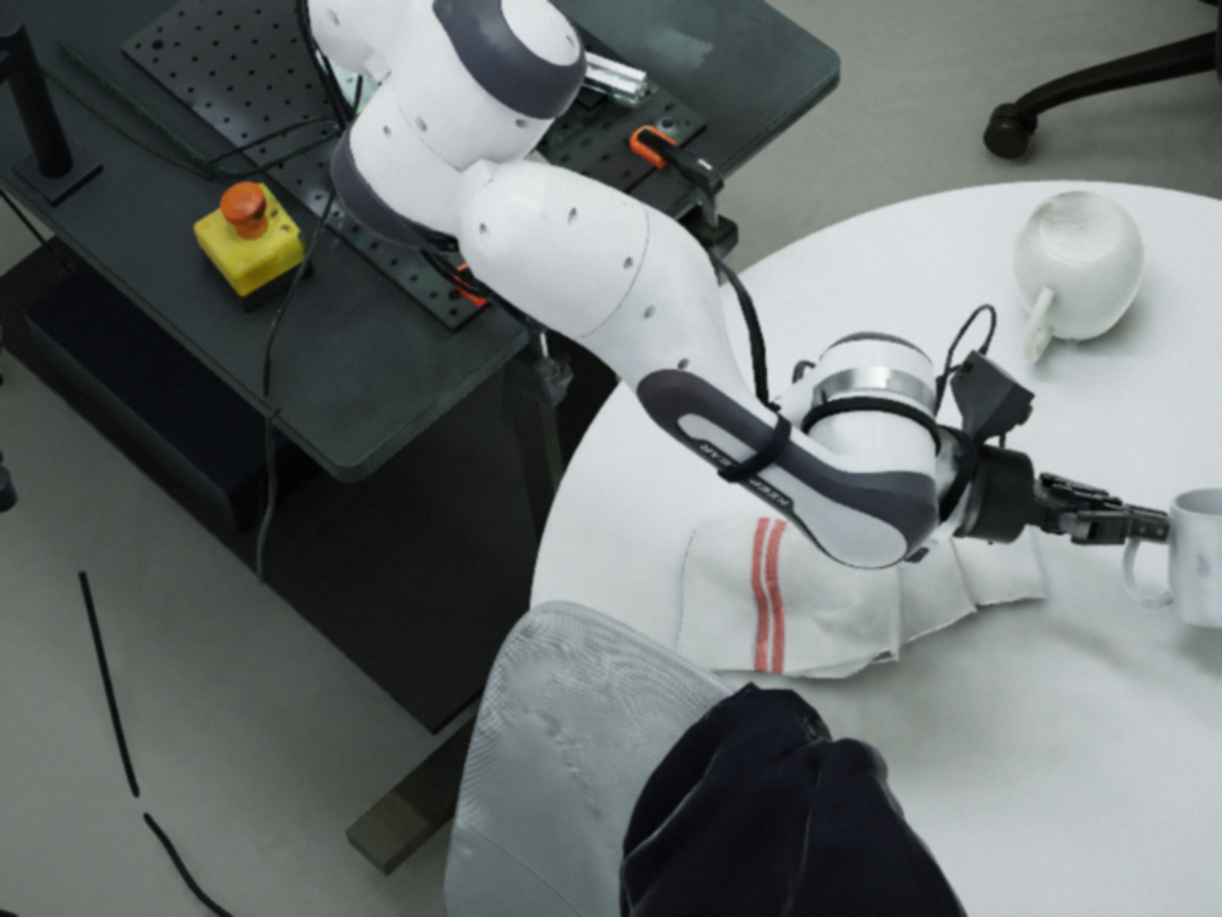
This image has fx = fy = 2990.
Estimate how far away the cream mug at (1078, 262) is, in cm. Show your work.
True span ≈ 13.0 cm
Edge pixels: (1070, 191), (1087, 339)
Span in the image = √((1087 - 1070)² + (339 - 191)²) = 149 px
Depth = focal length · true span / span in the image = 2990 · 13.0 / 149 = 260.9 cm
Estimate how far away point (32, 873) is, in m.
3.236
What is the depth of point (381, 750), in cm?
328.6
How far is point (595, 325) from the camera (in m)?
2.108
